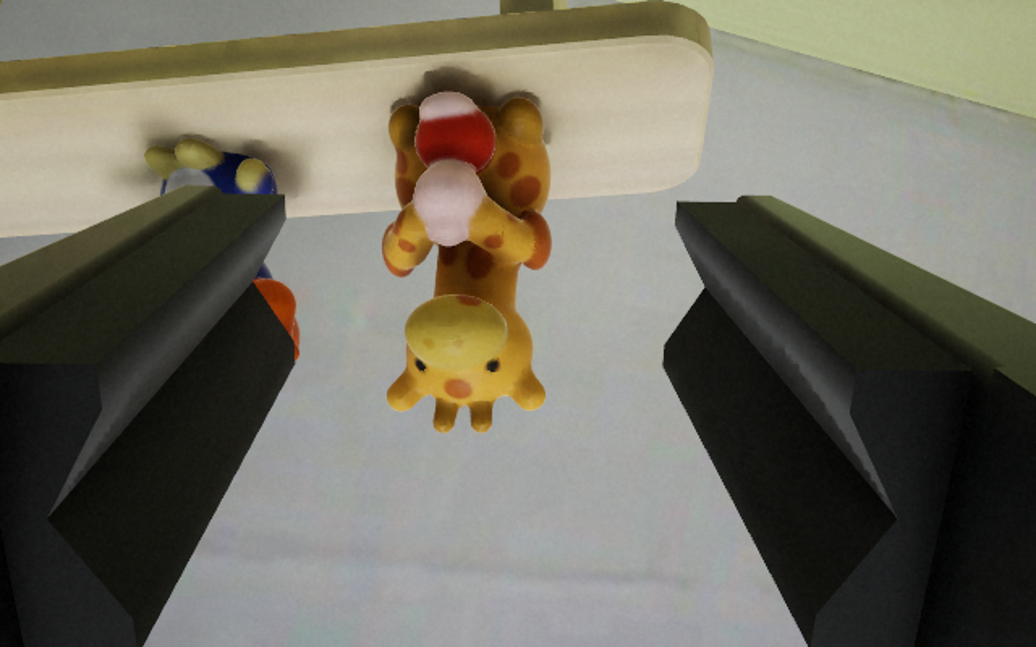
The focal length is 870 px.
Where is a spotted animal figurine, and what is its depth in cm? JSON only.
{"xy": [444, 165], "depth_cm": 13.5}
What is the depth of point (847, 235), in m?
0.086
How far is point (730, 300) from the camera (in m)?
0.088
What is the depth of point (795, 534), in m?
0.067
